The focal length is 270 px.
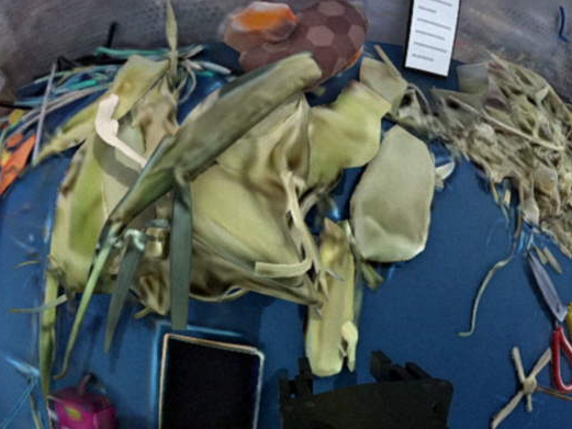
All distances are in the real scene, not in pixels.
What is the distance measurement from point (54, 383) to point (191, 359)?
0.171 meters

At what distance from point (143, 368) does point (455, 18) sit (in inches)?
20.67

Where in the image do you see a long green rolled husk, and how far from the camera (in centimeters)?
(284, 76), 19.9 centimeters

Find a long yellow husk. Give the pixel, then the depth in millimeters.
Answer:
(339, 256), 207 millimeters

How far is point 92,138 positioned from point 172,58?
0.138m

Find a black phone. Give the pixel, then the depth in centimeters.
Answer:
(203, 371), 17.5 centimeters

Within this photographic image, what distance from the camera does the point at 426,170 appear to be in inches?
8.48

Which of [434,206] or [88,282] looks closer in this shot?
[88,282]

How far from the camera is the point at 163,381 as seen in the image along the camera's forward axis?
17.0cm

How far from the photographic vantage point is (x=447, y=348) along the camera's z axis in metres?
0.193

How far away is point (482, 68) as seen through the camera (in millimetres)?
268

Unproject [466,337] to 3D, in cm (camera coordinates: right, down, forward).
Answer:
(16.6, 11.1, 19.6)

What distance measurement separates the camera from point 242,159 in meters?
0.187

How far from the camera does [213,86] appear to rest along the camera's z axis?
0.288 meters

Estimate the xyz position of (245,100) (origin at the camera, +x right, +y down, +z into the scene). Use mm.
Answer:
(-29, -82, 184)

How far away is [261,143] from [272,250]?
86 millimetres

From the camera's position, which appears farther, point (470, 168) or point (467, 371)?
point (470, 168)

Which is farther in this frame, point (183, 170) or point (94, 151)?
point (94, 151)

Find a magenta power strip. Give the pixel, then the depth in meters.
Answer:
(86, 422), 0.129 meters

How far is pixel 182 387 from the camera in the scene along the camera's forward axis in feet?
0.553

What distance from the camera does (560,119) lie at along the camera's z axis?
0.234 m

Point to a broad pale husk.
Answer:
(383, 221)
